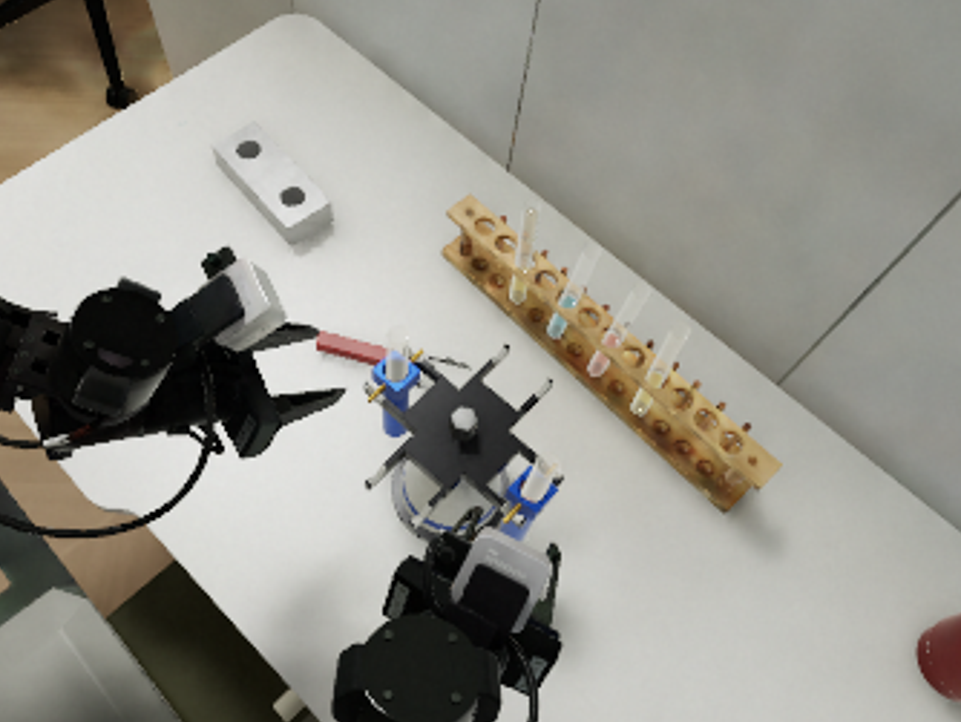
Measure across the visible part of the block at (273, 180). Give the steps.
Actual size ≈ 6.6 cm
Edge pixels: (250, 202), (293, 162)
Size in the image = √((293 - 250)² + (202 - 162)²) = 59 px
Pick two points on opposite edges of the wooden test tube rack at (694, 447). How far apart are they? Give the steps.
Actual size ≈ 40.5 cm
Edge pixels: (450, 207), (759, 489)
Size in the image = √((759 - 450)² + (489 - 207)²) = 418 px
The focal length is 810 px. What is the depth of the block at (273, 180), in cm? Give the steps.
Distance from the camera = focal length · actual size / size in the image = 810 · 6.6 / 59 = 90.6 cm
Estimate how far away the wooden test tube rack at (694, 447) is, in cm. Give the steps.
Distance from the camera = focal length · actual size / size in the image = 810 · 40.5 / 418 = 78.5 cm
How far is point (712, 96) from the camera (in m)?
0.698
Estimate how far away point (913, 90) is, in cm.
56.9
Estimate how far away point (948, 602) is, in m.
0.772
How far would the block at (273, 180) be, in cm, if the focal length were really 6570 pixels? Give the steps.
Distance from the camera = focal length · actual size / size in the image = 6570 · 6.6 / 59 = 734.9 cm
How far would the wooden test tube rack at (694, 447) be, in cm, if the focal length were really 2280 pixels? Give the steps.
Distance from the camera = focal length · actual size / size in the image = 2280 · 40.5 / 418 = 220.9 cm
